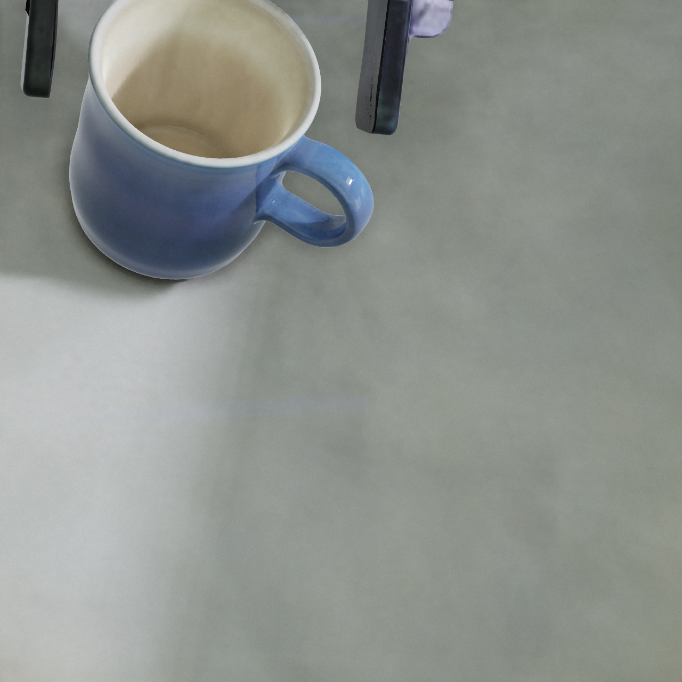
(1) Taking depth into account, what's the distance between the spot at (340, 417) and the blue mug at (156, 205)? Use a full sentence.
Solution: The real-world distance between the spot at (340, 417) and the blue mug at (156, 205) is approximately 8.2 centimeters.
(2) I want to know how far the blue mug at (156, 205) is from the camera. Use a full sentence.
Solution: The blue mug at (156, 205) appears at a camera distance of 51.1 centimeters.
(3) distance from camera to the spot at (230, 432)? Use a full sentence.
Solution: The distance from the camera to the spot at (230, 432) is 53.1 centimeters.
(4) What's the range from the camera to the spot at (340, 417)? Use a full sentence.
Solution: The camera sees the spot at (340, 417) at a depth of 54.2 centimeters.
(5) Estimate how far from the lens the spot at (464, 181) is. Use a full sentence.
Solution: From where the picture was taken, the spot at (464, 181) is about 59.4 centimeters away.
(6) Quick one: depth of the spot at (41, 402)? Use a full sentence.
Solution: The z-distance from the camera to the spot at (41, 402) is 52.1 centimeters.
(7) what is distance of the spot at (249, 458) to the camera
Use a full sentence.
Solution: From the lens, the spot at (249, 458) is about 52.8 centimeters away.
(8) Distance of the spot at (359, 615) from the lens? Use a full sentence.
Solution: The depth of the spot at (359, 615) is 51.3 centimeters.
